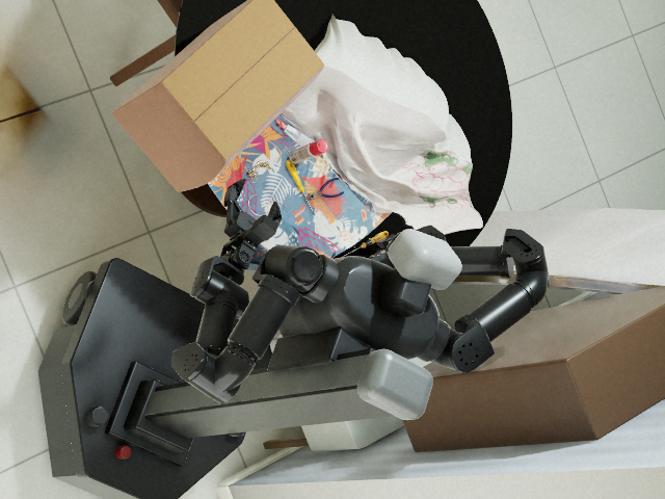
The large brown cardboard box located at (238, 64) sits 333 centimetres from the camera.
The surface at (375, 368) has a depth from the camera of 289 centimetres.
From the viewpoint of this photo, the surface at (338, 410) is 312 centimetres away.
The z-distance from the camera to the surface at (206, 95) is 327 centimetres.
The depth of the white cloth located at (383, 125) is 369 centimetres.
